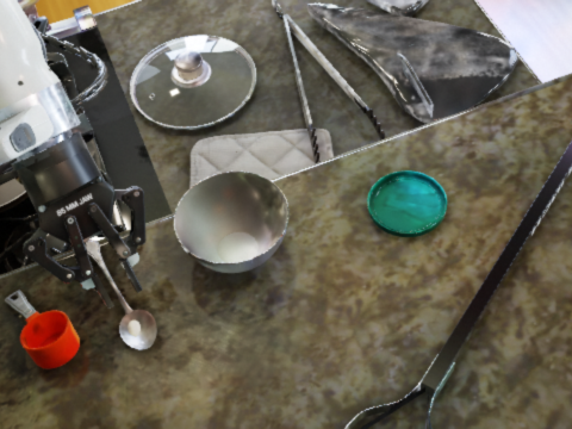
the glass pan lid seen at 186,74 z distance from camera - 1.409 m
the green disc seen at 406,193 observed depth - 1.090 m
viewer distance to the steel mixing bowl seen at 240,205 - 1.073 m
point 409,2/the silver spoon seen at 142,343 farther from lens - Point 409,2
far object point 31,4 vs point 427,43 - Point 31,4
point 256,340 z distance from camera - 0.994 m
farther item, point 30,53 vs point 265,16 - Point 265,16
